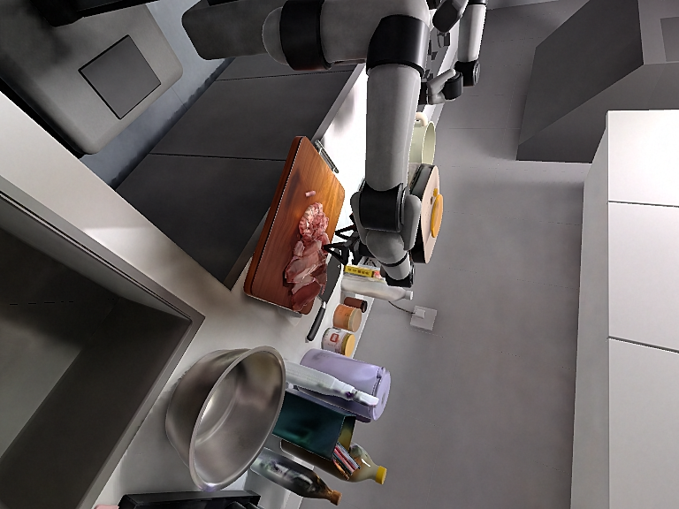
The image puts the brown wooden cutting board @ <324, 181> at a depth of 94 cm.
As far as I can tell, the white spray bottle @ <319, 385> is 86 cm from the camera.
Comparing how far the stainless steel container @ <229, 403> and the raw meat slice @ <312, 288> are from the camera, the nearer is the stainless steel container.
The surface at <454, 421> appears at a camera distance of 110 cm.
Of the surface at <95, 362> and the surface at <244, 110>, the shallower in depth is the surface at <95, 362>.
